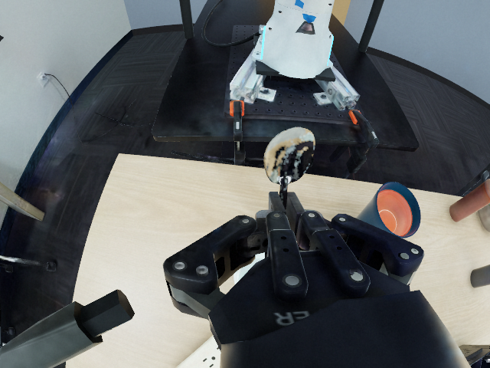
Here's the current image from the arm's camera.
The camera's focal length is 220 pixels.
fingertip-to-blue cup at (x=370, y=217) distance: 18.8 cm
